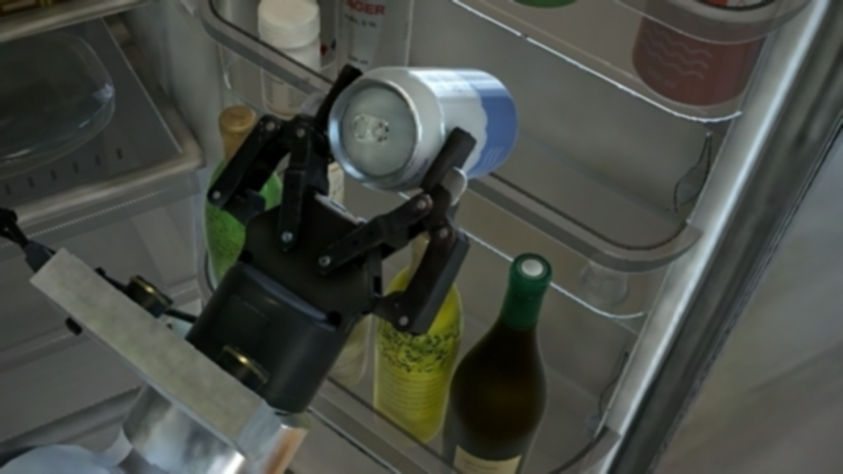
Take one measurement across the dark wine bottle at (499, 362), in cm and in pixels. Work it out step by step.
Real span ≈ 6.2 cm
Endpoints: (463, 357), (545, 370)
Span in the image = sqrt((545 - 463)^2 + (370 - 357)^2) = 83 px
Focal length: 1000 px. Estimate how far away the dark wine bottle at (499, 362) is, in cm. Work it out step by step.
Distance from the camera = focal length * real span / span in the image = 1000 * 6.2 / 83 = 74.7 cm
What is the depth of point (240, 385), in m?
0.430
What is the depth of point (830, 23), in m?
0.524
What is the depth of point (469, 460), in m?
0.793
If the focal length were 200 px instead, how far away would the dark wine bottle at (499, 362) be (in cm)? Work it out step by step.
Distance from the camera = focal length * real span / span in the image = 200 * 6.2 / 83 = 14.9 cm
